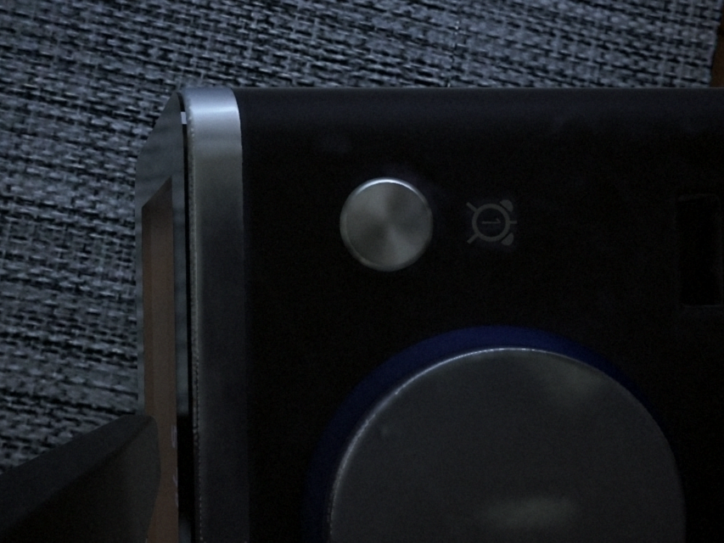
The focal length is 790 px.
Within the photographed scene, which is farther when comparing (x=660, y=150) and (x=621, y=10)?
(x=621, y=10)

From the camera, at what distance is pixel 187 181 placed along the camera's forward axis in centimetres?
8.4

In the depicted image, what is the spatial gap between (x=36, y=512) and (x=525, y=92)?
0.07 m

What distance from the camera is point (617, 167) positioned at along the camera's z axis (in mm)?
89

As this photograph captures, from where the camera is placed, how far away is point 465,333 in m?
0.09

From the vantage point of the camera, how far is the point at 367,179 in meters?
0.09

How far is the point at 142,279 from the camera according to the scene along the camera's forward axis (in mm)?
130

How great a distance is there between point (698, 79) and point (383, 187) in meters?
0.13

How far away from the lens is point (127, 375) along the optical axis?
163mm

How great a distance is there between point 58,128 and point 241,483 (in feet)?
0.35

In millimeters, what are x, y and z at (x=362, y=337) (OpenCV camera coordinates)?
(0, 7, 86)

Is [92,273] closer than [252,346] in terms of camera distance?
No

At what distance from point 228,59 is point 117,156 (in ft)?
0.10

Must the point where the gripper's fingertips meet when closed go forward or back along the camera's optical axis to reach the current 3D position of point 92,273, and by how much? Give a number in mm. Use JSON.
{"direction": "forward", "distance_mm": 54}

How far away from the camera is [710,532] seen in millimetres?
90

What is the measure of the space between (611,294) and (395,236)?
0.083 feet

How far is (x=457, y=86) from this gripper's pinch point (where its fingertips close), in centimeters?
9.4

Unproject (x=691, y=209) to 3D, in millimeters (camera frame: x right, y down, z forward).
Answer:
(38, -7, 91)

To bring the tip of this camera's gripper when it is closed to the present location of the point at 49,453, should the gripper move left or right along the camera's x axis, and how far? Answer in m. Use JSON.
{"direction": "left", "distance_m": 0.044}

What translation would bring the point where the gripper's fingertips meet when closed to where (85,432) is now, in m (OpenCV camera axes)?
(-0.066, 0.008, 0.053)

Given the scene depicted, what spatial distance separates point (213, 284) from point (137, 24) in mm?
102

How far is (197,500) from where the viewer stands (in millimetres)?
83

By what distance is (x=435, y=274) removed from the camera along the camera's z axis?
8.7 centimetres

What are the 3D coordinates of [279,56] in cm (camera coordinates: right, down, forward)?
(-1.8, -4.6, 16.9)

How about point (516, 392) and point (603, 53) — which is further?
point (603, 53)
